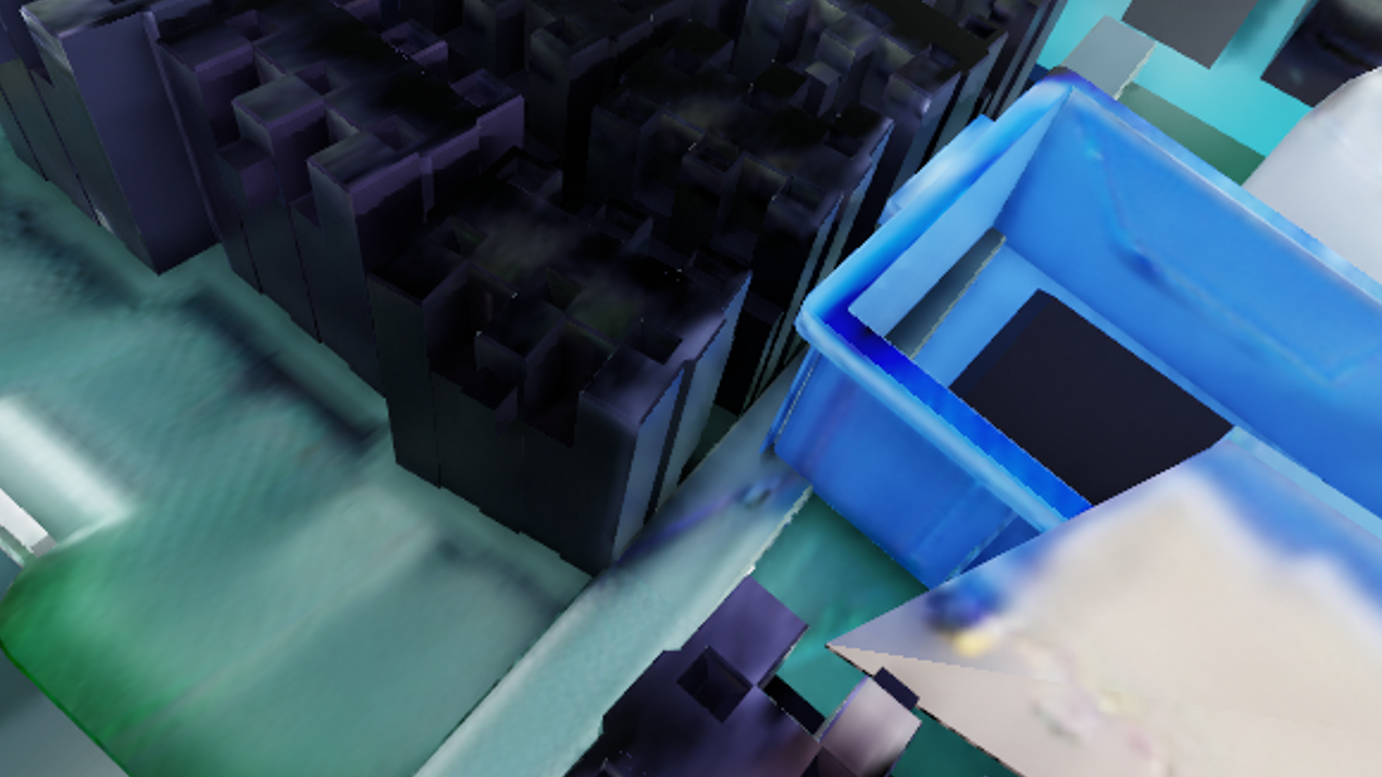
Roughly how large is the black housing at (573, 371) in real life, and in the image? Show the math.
Physical size ≈ 14.0 cm
Endpoints: (374, 267), (700, 438)
Size in pixels = √((700 - 374)² + (438 - 267)²) = 368 px
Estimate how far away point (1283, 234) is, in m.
0.458
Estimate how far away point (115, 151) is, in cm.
38.3
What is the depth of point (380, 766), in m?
0.339
